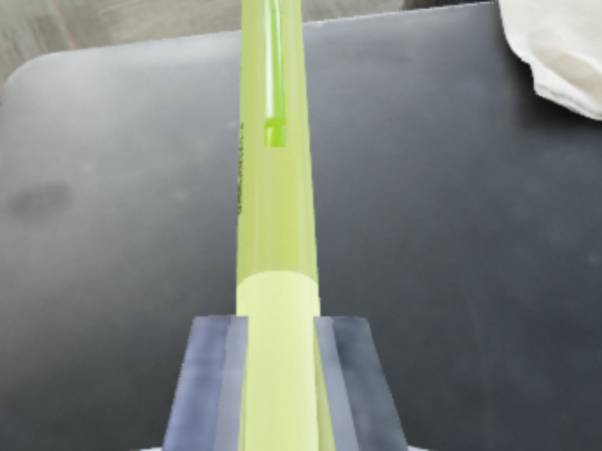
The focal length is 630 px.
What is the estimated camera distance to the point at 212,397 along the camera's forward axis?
0.067 meters

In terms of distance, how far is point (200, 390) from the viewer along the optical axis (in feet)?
0.224

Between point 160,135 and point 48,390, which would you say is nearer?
point 48,390

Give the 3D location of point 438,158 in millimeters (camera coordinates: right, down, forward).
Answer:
(56, -28, 263)

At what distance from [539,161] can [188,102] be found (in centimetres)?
14.9

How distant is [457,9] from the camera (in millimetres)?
308

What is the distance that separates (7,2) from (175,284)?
128.3cm

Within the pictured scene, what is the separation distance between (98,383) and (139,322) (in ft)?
0.080

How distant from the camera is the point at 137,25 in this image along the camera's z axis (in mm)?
1263

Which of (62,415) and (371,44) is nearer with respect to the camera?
(62,415)

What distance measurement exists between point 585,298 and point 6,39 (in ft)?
4.159

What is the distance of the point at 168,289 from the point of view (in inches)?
8.90

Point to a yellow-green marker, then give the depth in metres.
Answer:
(273,124), 0.104 metres

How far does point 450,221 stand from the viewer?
0.248m

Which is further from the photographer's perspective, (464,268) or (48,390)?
(464,268)

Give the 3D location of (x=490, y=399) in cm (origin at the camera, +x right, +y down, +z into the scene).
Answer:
(6.3, 5.7, 21.4)

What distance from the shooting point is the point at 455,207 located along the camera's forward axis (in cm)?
25.1

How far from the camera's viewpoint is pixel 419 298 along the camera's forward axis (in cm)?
23.1
